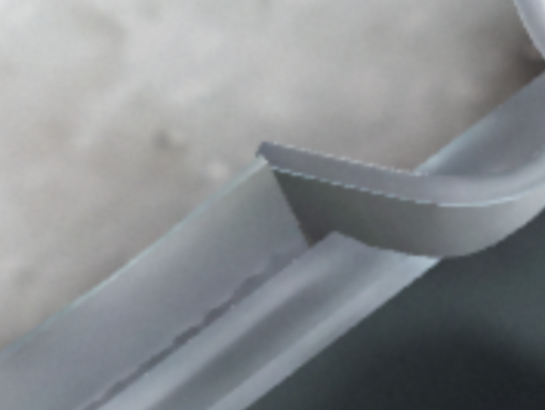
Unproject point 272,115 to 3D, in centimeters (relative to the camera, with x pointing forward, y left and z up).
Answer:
(37.8, 0.0, 0.9)

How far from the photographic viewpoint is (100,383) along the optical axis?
0.350m

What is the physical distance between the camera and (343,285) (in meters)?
0.351

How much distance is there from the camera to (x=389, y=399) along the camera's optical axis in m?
0.345

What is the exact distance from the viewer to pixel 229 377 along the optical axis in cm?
34.8

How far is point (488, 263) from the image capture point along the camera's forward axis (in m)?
0.351

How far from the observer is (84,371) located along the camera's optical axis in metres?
0.348

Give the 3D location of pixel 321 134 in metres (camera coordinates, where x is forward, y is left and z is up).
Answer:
(0.375, -0.005, 0.007)

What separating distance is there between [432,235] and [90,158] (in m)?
0.051

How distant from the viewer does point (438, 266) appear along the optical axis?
0.352 metres

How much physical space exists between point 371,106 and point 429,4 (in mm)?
13

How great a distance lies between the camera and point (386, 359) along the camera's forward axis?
1.140ft

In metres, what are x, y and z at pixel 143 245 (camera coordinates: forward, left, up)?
(0.373, 0.013, -0.004)

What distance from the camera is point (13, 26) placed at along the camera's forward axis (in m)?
0.390
